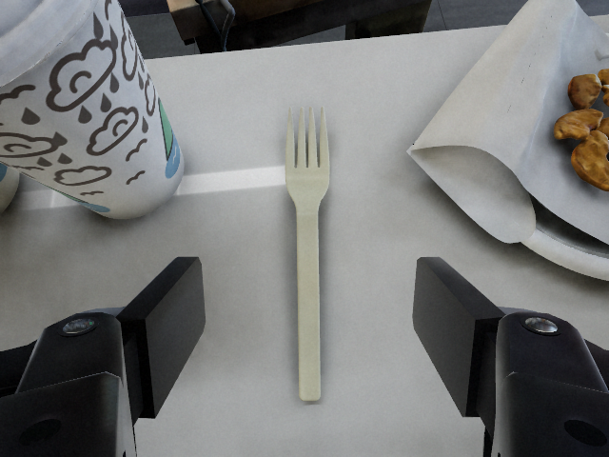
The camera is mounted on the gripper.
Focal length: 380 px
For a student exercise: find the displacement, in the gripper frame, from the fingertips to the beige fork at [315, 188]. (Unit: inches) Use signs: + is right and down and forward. (+0.2, -0.6, +3.9)
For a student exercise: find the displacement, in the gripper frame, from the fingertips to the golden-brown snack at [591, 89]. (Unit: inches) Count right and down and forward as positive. (+5.9, -2.6, +4.2)
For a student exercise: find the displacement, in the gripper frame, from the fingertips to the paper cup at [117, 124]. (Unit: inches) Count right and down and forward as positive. (-2.8, -1.9, +1.7)
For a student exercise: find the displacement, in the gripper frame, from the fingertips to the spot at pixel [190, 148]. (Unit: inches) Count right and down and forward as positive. (-2.6, -1.4, +4.8)
